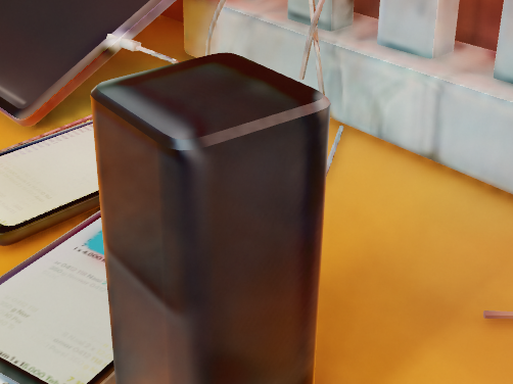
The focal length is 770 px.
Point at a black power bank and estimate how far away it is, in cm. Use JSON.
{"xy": [187, 196], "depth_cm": 19.7}
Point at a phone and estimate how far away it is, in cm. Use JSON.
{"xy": [15, 194], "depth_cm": 41.2}
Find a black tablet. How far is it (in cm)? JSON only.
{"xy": [11, 53], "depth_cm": 56.1}
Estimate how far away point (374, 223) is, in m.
0.396
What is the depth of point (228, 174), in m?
0.200
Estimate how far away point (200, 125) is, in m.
0.200
